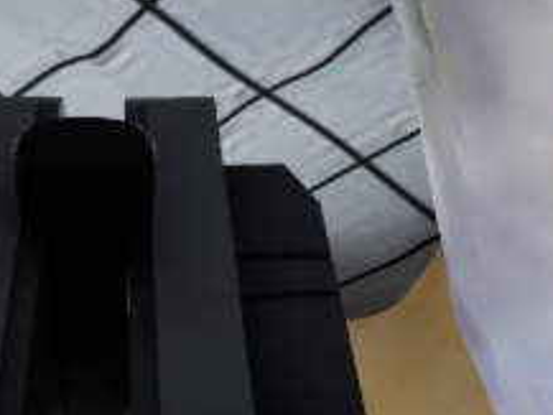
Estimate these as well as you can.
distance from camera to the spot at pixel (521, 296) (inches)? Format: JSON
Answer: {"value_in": 8.3}
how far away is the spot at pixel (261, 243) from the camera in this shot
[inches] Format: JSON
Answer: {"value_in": 3.7}
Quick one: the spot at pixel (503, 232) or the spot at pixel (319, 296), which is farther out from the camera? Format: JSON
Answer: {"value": "spot at pixel (503, 232)"}
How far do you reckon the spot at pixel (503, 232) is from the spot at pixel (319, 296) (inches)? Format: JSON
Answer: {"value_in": 4.4}
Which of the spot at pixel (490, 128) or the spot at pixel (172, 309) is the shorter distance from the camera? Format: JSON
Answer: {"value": "spot at pixel (172, 309)"}
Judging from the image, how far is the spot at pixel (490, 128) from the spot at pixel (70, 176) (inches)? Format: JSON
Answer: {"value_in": 4.1}
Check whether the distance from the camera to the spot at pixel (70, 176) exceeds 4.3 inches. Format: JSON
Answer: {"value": false}
